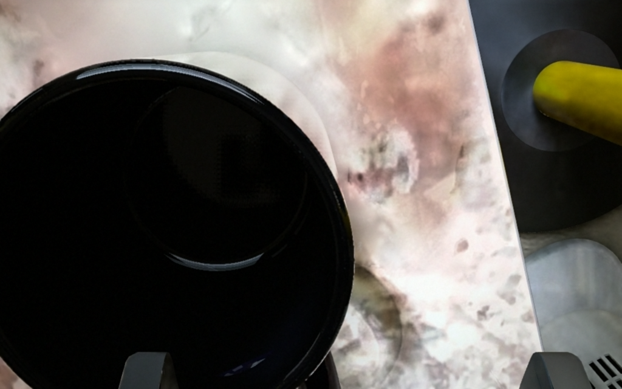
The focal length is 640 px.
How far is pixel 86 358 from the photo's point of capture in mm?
155

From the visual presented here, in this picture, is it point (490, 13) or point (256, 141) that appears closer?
point (256, 141)

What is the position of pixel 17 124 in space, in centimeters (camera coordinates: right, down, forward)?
(-5.7, -1.4, 12.5)

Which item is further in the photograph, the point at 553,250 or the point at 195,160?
the point at 553,250

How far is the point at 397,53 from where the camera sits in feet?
0.708

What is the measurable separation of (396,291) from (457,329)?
0.092 ft

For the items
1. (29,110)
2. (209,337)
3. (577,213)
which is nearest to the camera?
(29,110)

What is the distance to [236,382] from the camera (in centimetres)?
15.2

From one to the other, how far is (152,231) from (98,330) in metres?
0.061

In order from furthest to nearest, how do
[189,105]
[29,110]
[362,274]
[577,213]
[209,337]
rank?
[577,213] → [362,274] → [189,105] → [209,337] → [29,110]

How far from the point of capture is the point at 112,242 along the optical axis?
20.5 cm

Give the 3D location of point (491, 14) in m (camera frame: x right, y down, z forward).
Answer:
(0.196, -0.196, 0.696)

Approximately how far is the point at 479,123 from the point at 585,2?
55.3 cm

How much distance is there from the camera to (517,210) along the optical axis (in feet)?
2.527

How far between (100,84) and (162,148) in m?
0.094

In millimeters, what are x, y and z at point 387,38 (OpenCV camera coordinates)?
(26, -52, 215)

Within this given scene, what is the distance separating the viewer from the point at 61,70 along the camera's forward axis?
0.713 feet

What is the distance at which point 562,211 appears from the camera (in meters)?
0.772

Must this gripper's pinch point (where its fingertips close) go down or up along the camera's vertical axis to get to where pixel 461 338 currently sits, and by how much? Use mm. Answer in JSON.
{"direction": "down", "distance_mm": 25}

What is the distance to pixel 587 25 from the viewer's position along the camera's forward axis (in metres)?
0.686

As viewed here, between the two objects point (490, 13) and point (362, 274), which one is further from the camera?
point (490, 13)

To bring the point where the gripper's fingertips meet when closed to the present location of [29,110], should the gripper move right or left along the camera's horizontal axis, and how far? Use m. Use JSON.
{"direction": "left", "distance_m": 0.061}

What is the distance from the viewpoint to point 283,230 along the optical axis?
0.735 ft

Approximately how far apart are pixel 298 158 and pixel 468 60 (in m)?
0.112

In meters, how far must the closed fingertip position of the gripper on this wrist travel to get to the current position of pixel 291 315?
0.056

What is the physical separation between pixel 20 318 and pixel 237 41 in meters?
0.114

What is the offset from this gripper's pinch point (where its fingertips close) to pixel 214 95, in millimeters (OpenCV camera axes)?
(-25, -49, 13)
